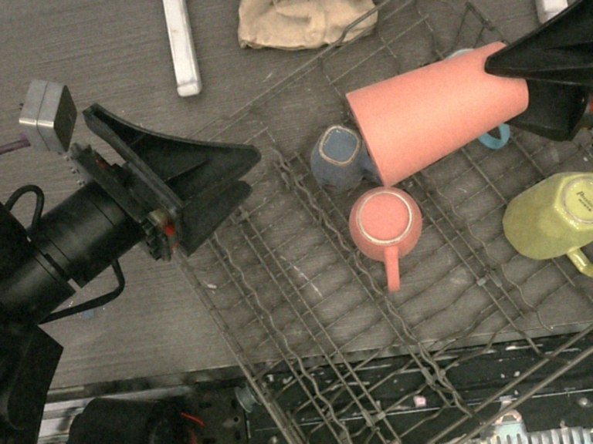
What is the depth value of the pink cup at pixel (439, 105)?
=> 374 mm
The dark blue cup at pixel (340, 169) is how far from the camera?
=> 543 mm
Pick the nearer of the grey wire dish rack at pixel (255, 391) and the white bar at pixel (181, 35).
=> the grey wire dish rack
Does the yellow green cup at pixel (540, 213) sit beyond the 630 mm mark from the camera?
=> no
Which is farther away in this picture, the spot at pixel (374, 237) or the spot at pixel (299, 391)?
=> the spot at pixel (299, 391)
